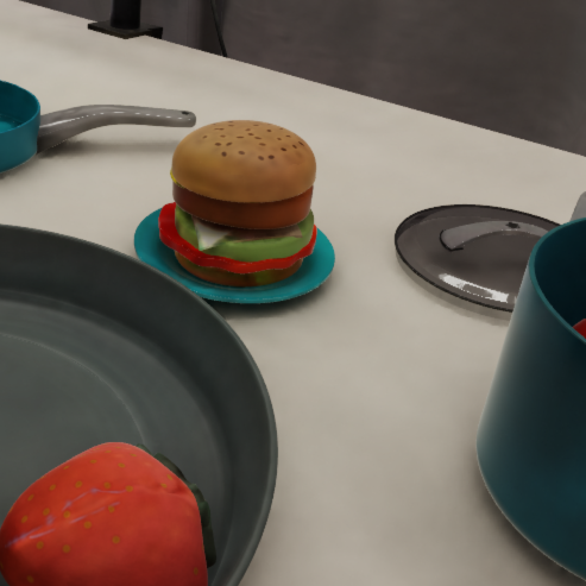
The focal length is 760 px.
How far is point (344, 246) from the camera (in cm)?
40.1
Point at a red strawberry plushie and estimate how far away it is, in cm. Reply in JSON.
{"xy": [114, 504], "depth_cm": 18.0}
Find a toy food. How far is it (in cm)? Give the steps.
Pixel: (300, 205)
Edge pixels: (175, 204), (310, 207)
Apparent size = √((310 − 175)² + (207 − 204)²) = 135 px
True size ≈ 6.2 cm
Distance = focal length × true size ÷ apparent size = 760 × 6.2 ÷ 135 = 34.9 cm
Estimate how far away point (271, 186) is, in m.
0.325
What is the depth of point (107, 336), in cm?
31.2
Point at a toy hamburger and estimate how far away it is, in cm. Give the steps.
Pixel: (251, 169)
Edge pixels: (172, 161), (316, 161)
Apparent size = 316 − 172 = 144 px
True size ≈ 6.5 cm
Distance = focal length × true size ÷ apparent size = 760 × 6.5 ÷ 144 = 34.3 cm
